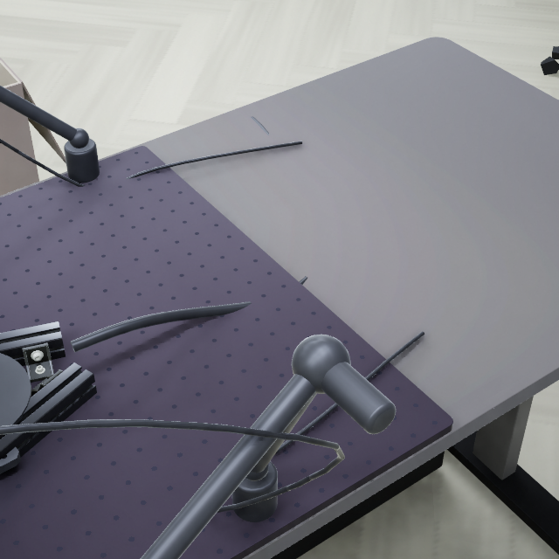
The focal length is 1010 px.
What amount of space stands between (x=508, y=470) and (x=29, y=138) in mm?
1252

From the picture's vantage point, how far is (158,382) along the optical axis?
110.6 cm

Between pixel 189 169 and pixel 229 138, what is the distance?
0.097m

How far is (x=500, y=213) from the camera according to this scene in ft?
4.456

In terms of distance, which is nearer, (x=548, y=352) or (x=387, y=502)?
(x=548, y=352)

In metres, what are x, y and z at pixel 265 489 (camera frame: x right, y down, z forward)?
(-0.013, 0.195, 0.936)

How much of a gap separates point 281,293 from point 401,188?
0.288m

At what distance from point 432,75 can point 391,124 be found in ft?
0.553

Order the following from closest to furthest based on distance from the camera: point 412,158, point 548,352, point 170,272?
point 548,352 < point 170,272 < point 412,158

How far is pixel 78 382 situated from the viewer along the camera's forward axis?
1065 millimetres

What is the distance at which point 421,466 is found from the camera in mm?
1950

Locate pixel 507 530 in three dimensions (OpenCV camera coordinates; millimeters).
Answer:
(432, 475, 1909)

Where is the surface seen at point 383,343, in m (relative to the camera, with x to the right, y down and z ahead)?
(0.120, 0.074, 1.168)

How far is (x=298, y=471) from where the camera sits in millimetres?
1013

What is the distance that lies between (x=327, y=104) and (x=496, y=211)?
1.163 feet

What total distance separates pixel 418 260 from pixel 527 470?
0.899 metres

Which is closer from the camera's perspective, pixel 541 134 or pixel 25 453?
pixel 25 453

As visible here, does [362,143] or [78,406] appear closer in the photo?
[78,406]

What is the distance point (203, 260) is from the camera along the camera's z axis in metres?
1.265

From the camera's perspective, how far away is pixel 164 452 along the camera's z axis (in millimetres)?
1031

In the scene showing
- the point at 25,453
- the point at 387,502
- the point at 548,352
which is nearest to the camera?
the point at 25,453

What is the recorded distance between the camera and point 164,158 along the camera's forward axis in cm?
145.9

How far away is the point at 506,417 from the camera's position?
1844 mm
